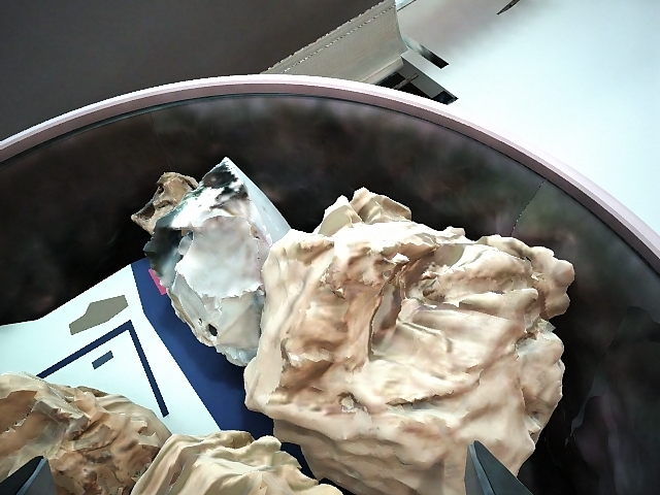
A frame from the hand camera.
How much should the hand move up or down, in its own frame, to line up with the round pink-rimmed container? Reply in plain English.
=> Target offset 4.4 cm up.
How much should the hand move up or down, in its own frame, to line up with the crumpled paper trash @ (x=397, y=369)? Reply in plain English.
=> Target offset 0.7 cm up.
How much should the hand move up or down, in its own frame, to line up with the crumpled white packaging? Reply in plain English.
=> Target offset 2.6 cm up.
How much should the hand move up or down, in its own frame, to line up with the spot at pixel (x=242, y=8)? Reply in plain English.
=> Target offset 6.9 cm up.
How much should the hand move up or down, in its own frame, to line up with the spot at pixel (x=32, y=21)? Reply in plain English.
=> Target offset 6.4 cm up.
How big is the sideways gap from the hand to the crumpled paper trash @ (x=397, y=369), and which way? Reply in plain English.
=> 2.8 cm to the right, more or less.
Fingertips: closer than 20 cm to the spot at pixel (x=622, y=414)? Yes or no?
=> yes
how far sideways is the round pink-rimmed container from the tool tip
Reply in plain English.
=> That's 6.6 cm to the right.
